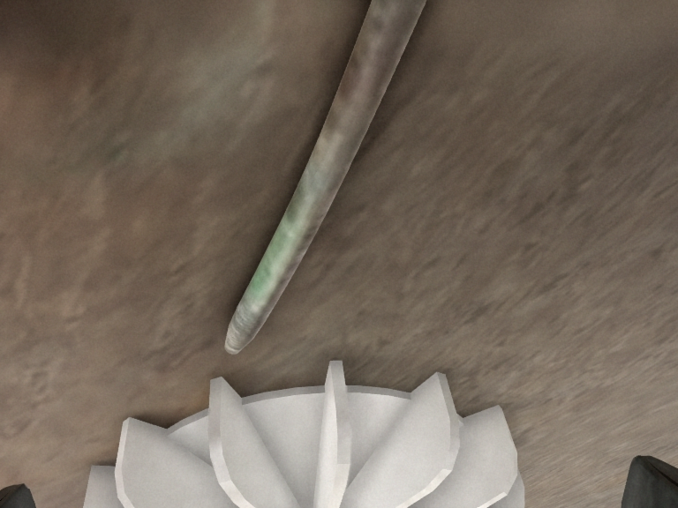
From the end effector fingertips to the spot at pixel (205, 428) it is 0.039 m.
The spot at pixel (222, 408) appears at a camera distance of 0.106 m.
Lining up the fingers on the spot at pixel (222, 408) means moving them 0.020 m to the left and 0.006 m up.
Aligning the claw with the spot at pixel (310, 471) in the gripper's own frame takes 0.004 m to the left and 0.020 m down.
